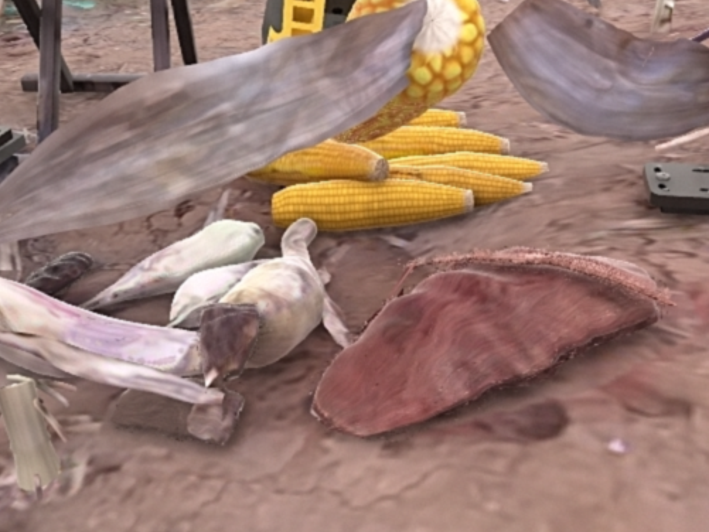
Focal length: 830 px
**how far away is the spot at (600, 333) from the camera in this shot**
about 47.4 centimeters

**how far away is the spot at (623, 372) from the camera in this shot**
about 47.1 centimeters

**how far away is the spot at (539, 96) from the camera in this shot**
about 36.4 centimeters

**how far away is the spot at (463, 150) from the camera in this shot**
about 85.3 centimeters

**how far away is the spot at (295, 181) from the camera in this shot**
about 84.1 centimeters

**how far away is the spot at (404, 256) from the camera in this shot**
about 74.3 centimeters

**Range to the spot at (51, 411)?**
about 53.5 centimeters

